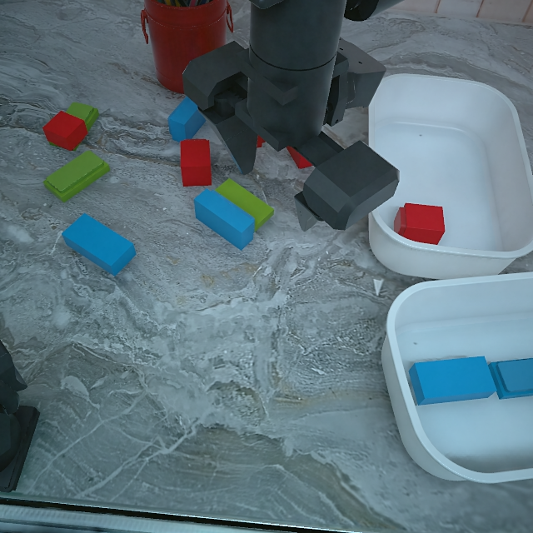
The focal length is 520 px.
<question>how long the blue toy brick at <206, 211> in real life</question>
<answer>7.1 cm</answer>
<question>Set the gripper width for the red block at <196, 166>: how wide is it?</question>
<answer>3.1 cm</answer>
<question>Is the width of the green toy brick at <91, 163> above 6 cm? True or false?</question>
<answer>False</answer>
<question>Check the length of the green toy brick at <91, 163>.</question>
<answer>6.4 cm</answer>
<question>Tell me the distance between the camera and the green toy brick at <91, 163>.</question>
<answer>57.0 cm</answer>
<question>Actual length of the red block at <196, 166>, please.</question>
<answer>5.0 cm</answer>
